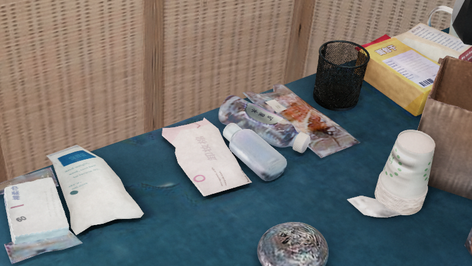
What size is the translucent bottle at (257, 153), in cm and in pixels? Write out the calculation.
True size ≈ 10.0 cm
Edge pixels: (235, 133), (280, 174)
Size in pixels = √((280 − 235)² + (174 − 133)²) = 61 px
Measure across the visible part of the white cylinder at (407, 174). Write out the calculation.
True size ≈ 14.3 cm
Edge pixels: (374, 216), (434, 141)
Size in pixels = √((434 − 374)² + (216 − 141)²) = 96 px
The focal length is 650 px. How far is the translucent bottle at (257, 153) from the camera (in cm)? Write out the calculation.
Depth = focal length × true size / size in pixels = 650 × 10.0 / 61 = 106.6 cm
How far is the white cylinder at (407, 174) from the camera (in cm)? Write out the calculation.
Depth = focal length × true size / size in pixels = 650 × 14.3 / 96 = 96.8 cm
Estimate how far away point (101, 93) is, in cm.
182.7
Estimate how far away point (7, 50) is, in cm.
160.6
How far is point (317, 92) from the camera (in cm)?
119.2
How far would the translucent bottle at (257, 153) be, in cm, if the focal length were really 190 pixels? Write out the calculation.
Depth = focal length × true size / size in pixels = 190 × 10.0 / 61 = 31.1 cm
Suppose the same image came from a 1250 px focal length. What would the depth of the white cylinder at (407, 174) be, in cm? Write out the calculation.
Depth = focal length × true size / size in pixels = 1250 × 14.3 / 96 = 186.2 cm
